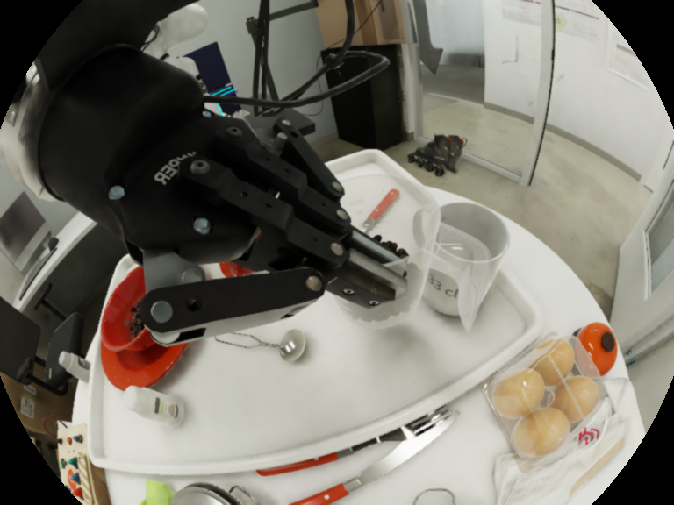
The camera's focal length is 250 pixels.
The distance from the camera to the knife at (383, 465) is 16 cm.
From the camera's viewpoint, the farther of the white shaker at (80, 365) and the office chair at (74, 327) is the office chair.
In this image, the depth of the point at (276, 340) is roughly 27 cm.
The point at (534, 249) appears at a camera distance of 28 cm.
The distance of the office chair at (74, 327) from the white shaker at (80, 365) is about 103 cm.
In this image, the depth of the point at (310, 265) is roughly 9 cm.
